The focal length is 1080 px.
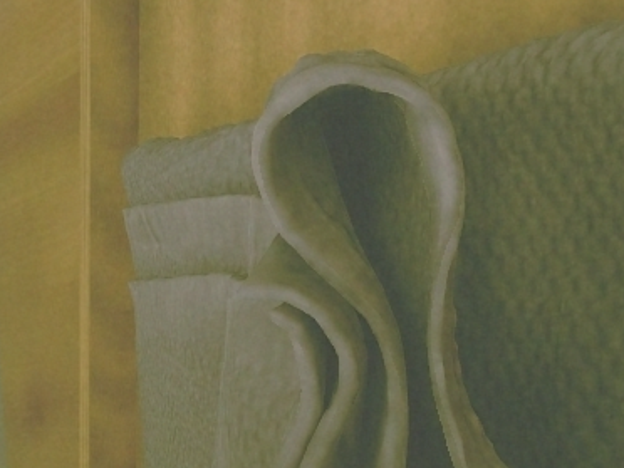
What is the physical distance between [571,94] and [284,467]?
8.9 cm

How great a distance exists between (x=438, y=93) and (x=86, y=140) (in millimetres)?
167

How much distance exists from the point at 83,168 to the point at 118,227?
22mm

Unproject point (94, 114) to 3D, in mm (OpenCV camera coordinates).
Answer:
(-69, -38, 351)

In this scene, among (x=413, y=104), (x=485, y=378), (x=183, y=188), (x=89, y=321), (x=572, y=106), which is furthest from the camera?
(x=89, y=321)

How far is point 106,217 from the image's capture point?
1.167 feet

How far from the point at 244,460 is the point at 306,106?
0.170ft

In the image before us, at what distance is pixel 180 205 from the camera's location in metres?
0.26

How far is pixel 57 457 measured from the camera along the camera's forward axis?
0.45m

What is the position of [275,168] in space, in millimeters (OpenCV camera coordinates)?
(-5, -9, 142)

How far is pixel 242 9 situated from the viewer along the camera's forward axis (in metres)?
0.31

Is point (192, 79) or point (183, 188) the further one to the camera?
point (192, 79)

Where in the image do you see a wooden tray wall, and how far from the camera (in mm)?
(111,41), 352 mm

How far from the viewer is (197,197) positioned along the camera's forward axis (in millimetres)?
249

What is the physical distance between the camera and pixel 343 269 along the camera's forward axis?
14.0 cm

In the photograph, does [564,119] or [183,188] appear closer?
[564,119]

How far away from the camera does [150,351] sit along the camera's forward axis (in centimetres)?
29.4

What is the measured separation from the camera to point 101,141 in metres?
0.35
